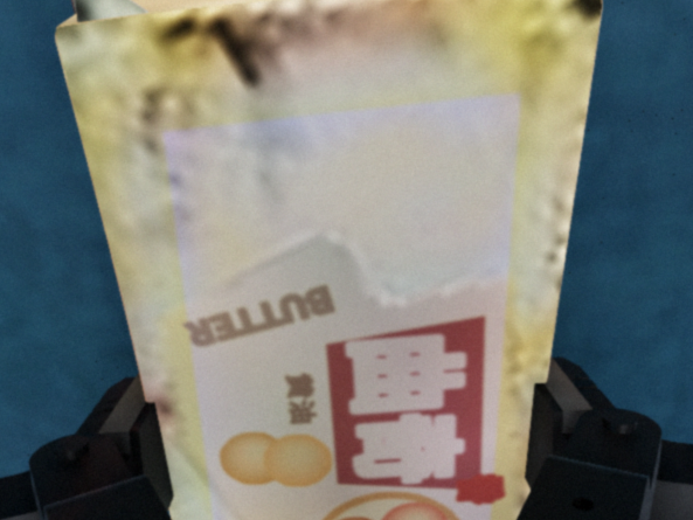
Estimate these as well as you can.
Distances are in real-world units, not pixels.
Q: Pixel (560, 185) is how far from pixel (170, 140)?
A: 5.9 cm
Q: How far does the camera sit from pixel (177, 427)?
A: 12.6 cm
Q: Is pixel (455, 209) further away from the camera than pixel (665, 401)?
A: Nope
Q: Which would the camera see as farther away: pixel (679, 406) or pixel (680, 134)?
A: Pixel (679, 406)
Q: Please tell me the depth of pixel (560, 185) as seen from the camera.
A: 10.6 cm
